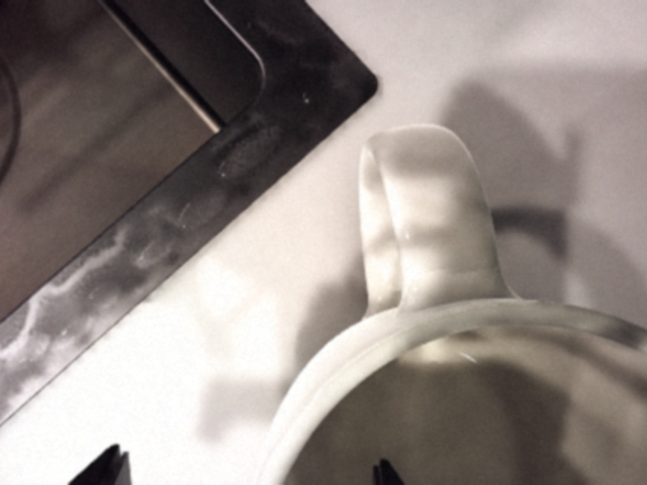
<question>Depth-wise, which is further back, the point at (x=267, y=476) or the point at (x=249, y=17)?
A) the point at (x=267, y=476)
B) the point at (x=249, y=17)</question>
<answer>B</answer>
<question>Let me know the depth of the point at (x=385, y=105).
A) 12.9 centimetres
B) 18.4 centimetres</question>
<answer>B</answer>
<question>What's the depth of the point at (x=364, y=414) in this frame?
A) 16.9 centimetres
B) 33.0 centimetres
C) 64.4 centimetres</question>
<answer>A</answer>
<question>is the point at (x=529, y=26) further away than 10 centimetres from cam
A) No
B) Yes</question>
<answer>B</answer>
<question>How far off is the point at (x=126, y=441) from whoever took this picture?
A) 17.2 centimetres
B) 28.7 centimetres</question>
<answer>A</answer>
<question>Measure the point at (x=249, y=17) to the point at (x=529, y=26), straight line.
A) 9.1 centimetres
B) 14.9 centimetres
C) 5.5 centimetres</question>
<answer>A</answer>
